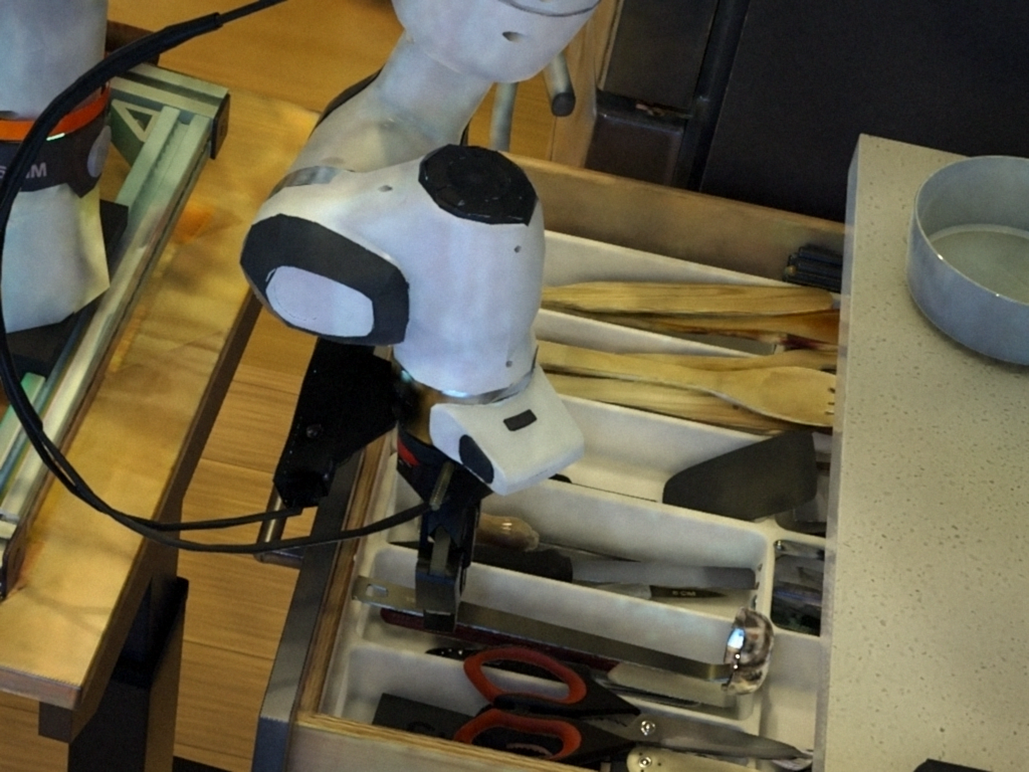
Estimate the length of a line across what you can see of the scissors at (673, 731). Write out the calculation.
True span: about 21.0 cm
Opposite edges: (479, 691), (797, 758)
Span in pixels = sqrt((797 - 479)^2 + (758 - 691)^2) = 325 px
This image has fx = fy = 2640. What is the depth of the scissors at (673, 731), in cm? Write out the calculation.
Depth = focal length * true span / span in pixels = 2640 * 21.0 / 325 = 170.6 cm
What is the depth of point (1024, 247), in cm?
196.4
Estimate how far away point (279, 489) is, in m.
1.590
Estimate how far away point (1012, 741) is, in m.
1.600
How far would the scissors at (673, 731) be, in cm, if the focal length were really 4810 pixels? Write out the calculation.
Depth = focal length * true span / span in pixels = 4810 * 21.0 / 325 = 310.8 cm
